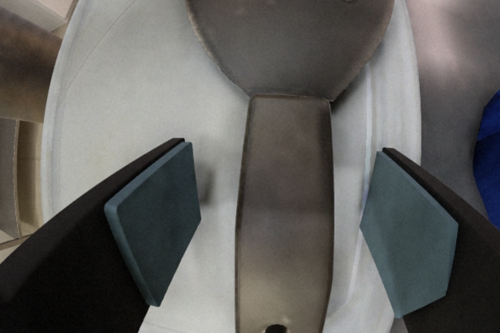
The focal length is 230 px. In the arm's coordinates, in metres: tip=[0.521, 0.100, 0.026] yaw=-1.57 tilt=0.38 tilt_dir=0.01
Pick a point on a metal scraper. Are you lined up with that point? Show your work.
Metal scraper: at (306, 26)
Spot straight below the gripper: (281, 184)
Offset right in the picture ≈ 0.006 m
Offset up in the picture ≈ 0.058 m
Picture right, in the arm's axes = (cos(yaw), sin(yaw)) = (cos(-1.57), sin(-1.57)) = (0.001, -1.000)
Picture up, in the arm's axes = (-sin(yaw), cos(yaw)) = (1.000, 0.001)
Move = offset right × picture right + offset up × picture up = 0.006 × (0.001, -1.000) + 0.058 × (1.000, 0.001) = (0.058, -0.006) m
Target = tip + move = (0.521, 0.100) + (0.058, -0.006) = (0.579, 0.094) m
Distance to move = √(0.058² + (-0.006)²) = 0.058 m
Lined up (within 0.02 m)? 0.058 ≥ 0.02, so no
